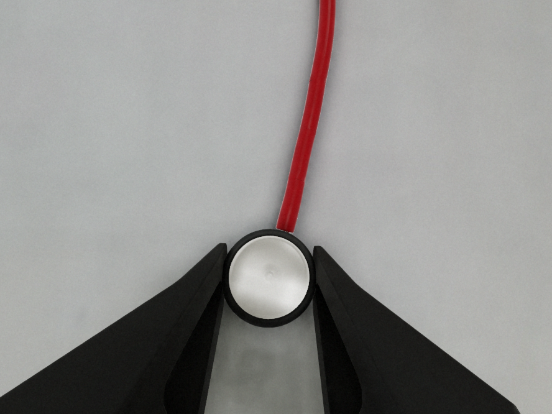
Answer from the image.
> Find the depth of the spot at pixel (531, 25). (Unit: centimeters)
Somewhere near 14.0 cm.
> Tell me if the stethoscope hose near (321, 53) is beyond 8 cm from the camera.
yes
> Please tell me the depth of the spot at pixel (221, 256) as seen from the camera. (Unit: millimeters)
Roughly 103 mm from the viewpoint.
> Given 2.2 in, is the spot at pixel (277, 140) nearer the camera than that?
no
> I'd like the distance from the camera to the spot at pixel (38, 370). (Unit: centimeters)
About 13.0 cm.
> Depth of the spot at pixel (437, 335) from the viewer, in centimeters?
It's 13.1 cm away.
